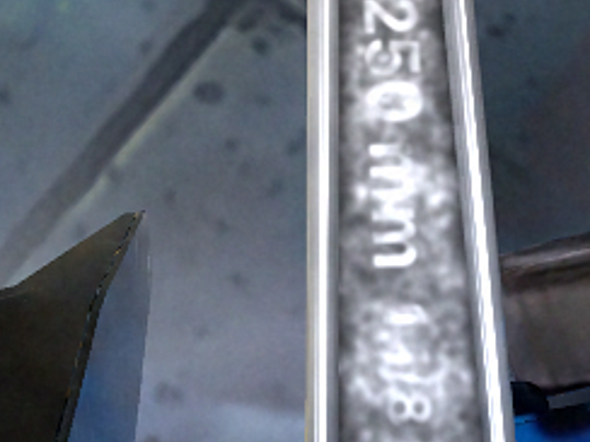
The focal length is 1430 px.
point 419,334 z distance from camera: 17 cm.
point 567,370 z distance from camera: 30 cm.
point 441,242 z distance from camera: 18 cm.
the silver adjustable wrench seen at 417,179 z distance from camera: 18 cm.
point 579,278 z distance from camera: 32 cm.
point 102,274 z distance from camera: 11 cm.
